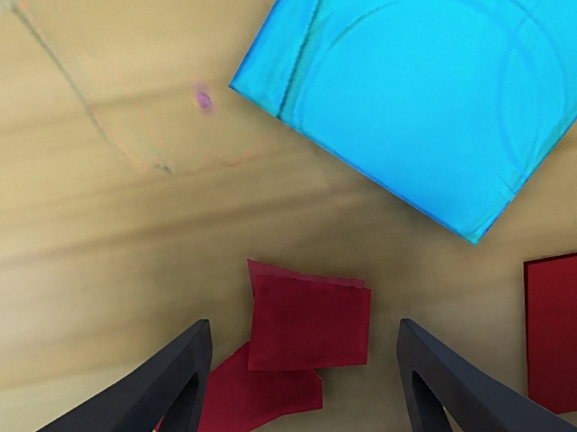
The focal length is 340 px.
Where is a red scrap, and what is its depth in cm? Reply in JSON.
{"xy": [299, 342], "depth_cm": 11.7}
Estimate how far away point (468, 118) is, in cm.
9.9
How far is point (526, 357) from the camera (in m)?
0.124
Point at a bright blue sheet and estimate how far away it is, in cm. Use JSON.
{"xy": [386, 26], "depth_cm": 9.3}
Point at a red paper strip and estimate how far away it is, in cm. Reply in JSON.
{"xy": [565, 342], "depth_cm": 12.2}
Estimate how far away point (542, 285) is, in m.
0.115
